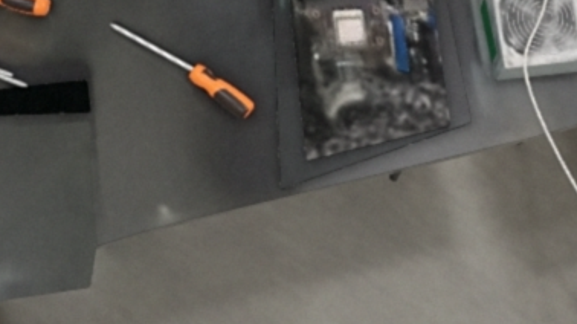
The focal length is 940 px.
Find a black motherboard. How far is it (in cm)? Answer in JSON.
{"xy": [377, 12], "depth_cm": 151.7}
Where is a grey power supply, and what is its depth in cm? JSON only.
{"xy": [562, 46], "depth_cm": 147.2}
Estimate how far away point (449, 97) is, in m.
1.512
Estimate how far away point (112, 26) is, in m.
1.481
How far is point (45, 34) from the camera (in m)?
1.471
